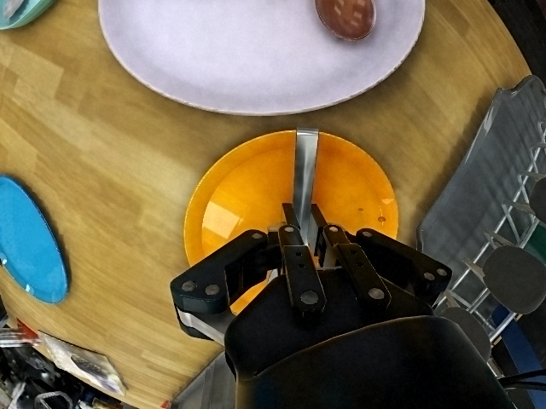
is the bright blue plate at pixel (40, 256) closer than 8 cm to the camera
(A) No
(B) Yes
A
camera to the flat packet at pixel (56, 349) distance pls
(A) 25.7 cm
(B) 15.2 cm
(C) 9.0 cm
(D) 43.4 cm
A
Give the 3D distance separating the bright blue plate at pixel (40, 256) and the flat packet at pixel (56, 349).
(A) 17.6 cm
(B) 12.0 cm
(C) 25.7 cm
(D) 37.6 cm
C
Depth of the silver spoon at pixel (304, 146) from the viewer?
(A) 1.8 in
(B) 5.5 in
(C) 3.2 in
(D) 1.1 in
B
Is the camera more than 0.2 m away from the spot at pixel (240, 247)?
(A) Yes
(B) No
B
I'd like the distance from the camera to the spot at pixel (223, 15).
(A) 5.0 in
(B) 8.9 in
A
